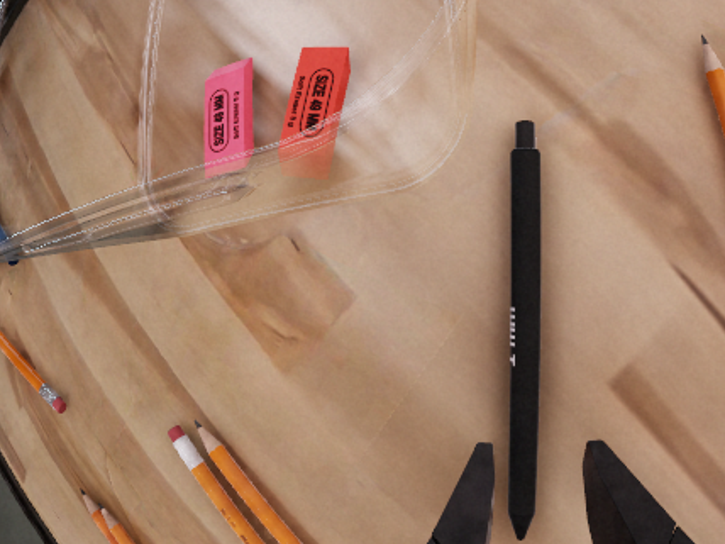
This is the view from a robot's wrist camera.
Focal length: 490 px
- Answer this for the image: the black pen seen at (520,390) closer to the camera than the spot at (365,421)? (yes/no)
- Yes
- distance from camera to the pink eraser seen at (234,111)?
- 183 mm
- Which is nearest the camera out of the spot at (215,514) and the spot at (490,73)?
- The spot at (490,73)
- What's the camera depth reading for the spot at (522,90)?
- 157 mm
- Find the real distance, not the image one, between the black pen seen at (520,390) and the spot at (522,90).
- 103 mm
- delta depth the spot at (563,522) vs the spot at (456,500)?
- 60 mm
